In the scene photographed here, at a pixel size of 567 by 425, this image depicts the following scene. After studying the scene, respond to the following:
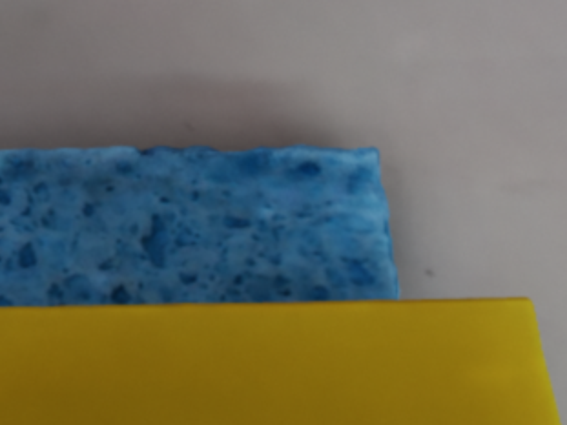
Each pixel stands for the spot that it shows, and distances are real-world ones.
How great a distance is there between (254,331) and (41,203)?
0.194ft

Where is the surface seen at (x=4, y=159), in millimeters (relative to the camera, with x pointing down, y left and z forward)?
(-8, 43, 153)

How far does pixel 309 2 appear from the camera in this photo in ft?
0.637

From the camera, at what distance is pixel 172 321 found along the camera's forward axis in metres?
0.103

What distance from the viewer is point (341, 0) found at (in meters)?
0.195

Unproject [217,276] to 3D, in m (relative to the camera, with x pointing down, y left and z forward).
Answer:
(0.009, 0.010, 0.147)

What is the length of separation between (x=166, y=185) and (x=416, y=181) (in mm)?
46

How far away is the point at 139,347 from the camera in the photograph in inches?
3.99

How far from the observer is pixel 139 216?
150 mm

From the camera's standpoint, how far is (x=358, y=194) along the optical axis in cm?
15.6

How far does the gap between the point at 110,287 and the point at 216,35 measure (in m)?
0.064

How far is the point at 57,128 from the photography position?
0.176 m

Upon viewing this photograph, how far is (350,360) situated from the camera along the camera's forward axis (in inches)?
4.00

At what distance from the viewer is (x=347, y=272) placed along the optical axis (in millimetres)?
149

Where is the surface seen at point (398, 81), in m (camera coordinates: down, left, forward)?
(-0.024, -0.020, 0.186)
